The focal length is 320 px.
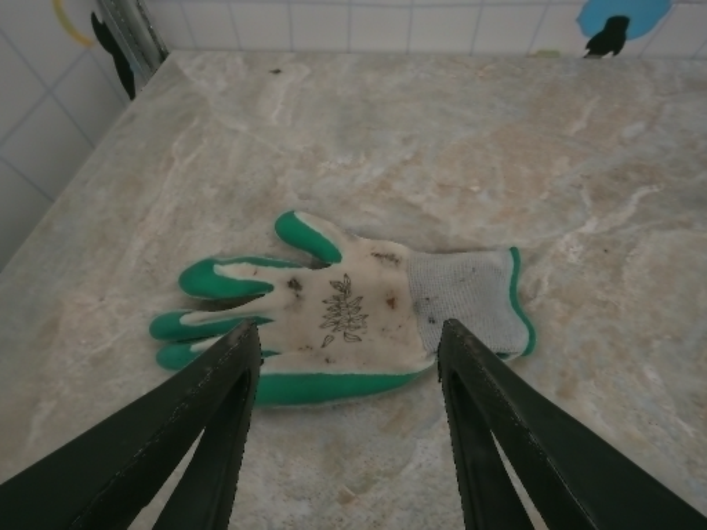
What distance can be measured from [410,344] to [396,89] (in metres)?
0.28

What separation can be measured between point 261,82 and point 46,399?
13.26 inches

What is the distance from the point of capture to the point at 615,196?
25.7 cm

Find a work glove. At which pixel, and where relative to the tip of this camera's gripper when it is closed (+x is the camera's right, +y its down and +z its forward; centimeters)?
(355, 337), offset (0.2, 2.0, 8.7)

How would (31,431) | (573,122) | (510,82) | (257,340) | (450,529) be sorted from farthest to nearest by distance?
(510,82)
(573,122)
(31,431)
(450,529)
(257,340)

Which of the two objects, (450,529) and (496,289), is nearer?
(450,529)

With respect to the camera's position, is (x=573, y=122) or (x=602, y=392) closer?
(x=602, y=392)

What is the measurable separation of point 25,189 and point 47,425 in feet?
0.81

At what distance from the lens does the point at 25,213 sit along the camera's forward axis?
0.31 m

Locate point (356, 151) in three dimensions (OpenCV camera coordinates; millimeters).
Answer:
(3, -103, 294)

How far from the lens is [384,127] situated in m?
0.31

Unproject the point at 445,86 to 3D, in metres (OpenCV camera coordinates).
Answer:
(0.097, -0.189, 0.343)

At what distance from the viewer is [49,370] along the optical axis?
0.20 metres

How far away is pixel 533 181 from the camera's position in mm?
268

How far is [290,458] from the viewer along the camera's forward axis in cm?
17.0

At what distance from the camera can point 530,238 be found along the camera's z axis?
0.24 meters

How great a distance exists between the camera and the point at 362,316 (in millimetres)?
196

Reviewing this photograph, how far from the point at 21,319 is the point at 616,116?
0.51m
